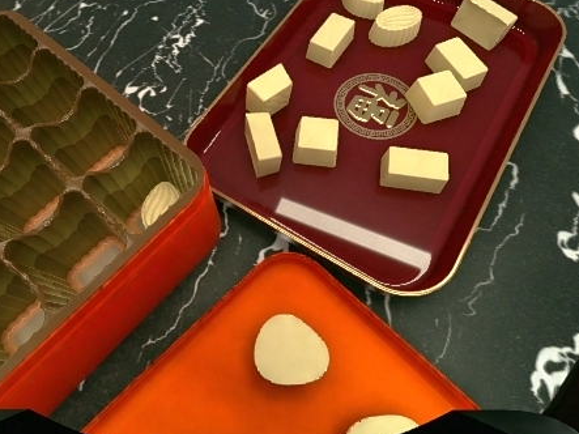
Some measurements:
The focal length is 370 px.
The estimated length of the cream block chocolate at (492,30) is 4 centimeters.
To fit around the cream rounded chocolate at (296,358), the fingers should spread 3 centimeters.
